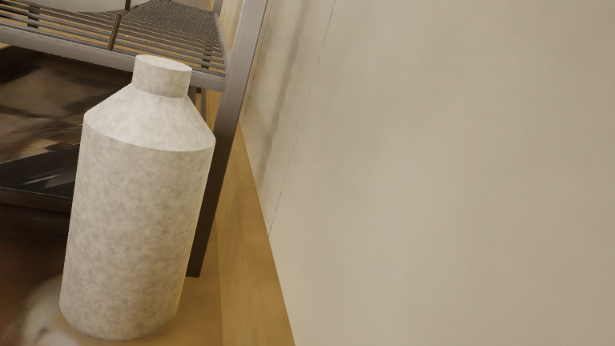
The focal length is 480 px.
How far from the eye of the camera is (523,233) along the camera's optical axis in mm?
81

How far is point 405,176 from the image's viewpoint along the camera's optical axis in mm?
125

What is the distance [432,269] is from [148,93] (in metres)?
0.147

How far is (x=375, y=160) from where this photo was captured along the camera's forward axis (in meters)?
0.144

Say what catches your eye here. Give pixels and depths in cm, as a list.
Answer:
- metal dish rack (103,55): 24.4 cm
- white bottle (156,202): 20.5 cm

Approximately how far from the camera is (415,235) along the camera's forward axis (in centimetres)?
11.5

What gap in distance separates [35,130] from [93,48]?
228 millimetres

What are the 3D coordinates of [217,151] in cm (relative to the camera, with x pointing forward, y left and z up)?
(27.0, 5.0, 1.2)

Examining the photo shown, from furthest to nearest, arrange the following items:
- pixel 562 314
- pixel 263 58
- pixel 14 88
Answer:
pixel 14 88 → pixel 263 58 → pixel 562 314

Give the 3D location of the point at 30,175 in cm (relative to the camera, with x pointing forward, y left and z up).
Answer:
(34.8, 20.0, -0.2)

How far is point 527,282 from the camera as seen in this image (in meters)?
0.079

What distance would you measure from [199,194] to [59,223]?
0.378ft

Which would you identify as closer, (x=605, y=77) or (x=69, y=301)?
(x=605, y=77)

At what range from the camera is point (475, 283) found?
9.1 centimetres

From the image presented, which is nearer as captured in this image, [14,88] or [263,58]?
[263,58]

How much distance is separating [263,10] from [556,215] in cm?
20.5

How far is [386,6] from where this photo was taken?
6.27 inches

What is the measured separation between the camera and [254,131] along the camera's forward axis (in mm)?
368
